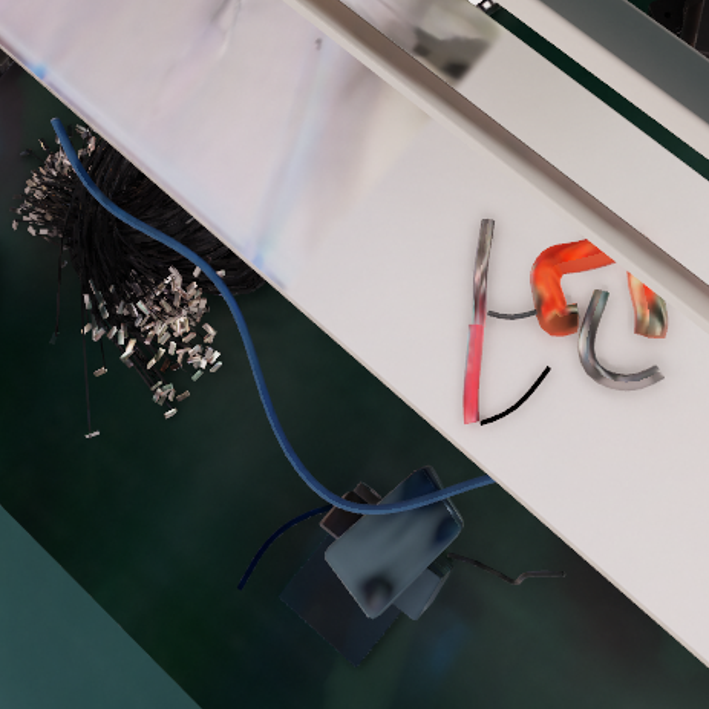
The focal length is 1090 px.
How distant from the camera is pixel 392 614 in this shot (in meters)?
1.28

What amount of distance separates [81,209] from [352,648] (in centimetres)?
59.9

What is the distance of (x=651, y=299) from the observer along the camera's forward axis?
32.68 inches

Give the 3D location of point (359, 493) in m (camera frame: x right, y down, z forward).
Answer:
(0.005, 0.145, 1.139)

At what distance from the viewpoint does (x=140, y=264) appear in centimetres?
126.8

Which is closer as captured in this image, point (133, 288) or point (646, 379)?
point (646, 379)

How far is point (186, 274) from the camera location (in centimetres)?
131.8

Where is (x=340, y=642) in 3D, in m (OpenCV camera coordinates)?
(-0.016, 0.335, 1.285)

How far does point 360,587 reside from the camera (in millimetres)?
1063

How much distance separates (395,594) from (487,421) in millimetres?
281

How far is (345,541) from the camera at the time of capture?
1.07m

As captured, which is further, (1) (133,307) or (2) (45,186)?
(2) (45,186)

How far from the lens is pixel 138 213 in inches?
48.66

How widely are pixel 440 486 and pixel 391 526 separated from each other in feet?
0.23

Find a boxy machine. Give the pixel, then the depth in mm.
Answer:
(392, 555), 1065 mm

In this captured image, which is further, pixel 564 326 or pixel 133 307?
pixel 133 307

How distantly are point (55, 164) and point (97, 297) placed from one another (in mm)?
247

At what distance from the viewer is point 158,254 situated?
1.24 meters
